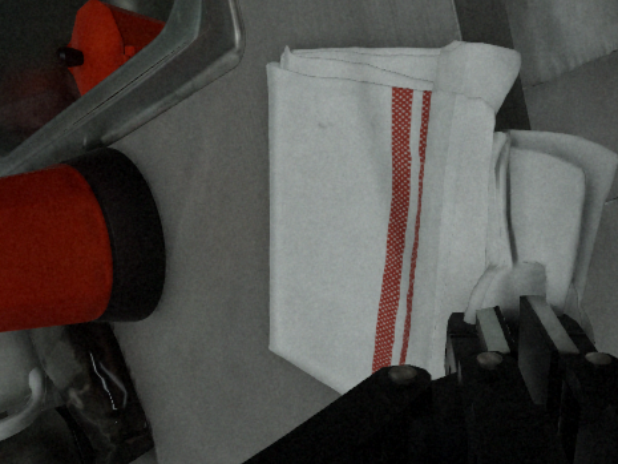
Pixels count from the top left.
(1) What depth does the camera see the white towel at (371, 241) at, in cm?
Solution: 25.0
(2) How far is the snack bag at (88, 352) located from the white towel at (371, 241), in cm?
Solution: 28.2
(3) Depth comparison between the snack bag at (88, 352) and the orange pot at (9, 249): which is farther?
Solution: snack bag
(4) Is the spot at pixel (257, 371) or the spot at pixel (617, 384) the nearer one?
Solution: spot at pixel (617, 384)
(5) Next: depth of the spot at pixel (411, 170) minus depth of the spot at pixel (437, 375). (Unit: cm)
Solution: 3.7
(6) Q: distance between the orange pot at (9, 249) and the spot at pixel (445, 104), in cm?
Solution: 26.0
(7) distance from camera to the spot at pixel (445, 104), in cm?
Solution: 18.6
(8) What's the z-distance of the spot at pixel (488, 374) from the camera, in cm?
Solution: 11.5
